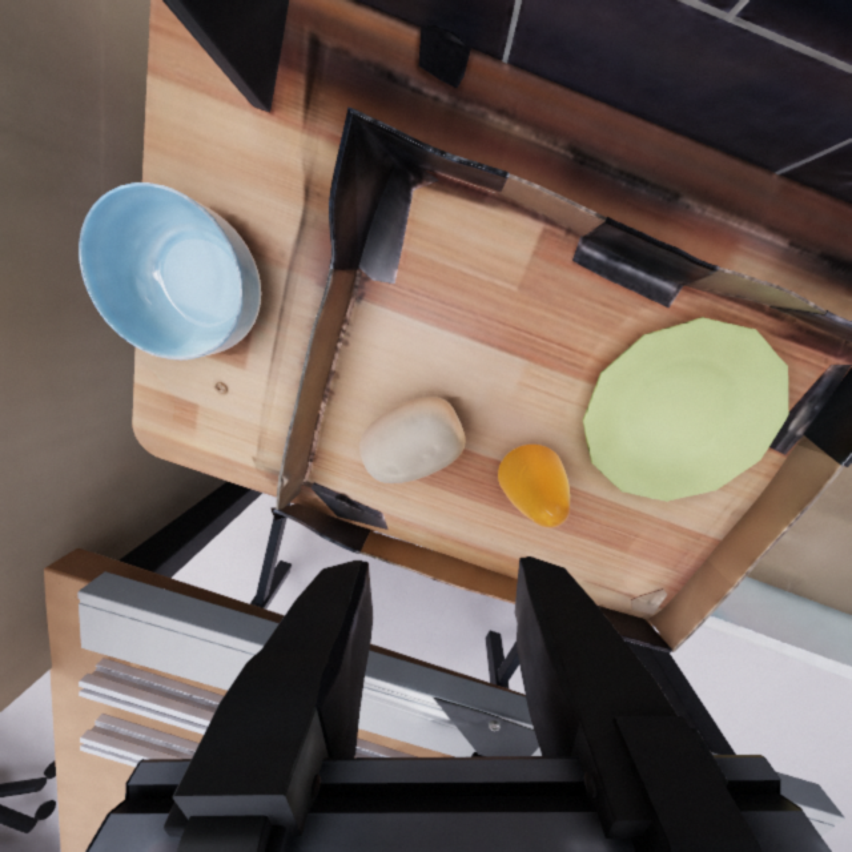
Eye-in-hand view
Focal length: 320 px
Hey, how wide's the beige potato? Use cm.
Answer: 5.1
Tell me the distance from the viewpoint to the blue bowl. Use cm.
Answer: 16.6
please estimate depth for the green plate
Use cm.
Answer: 17.3
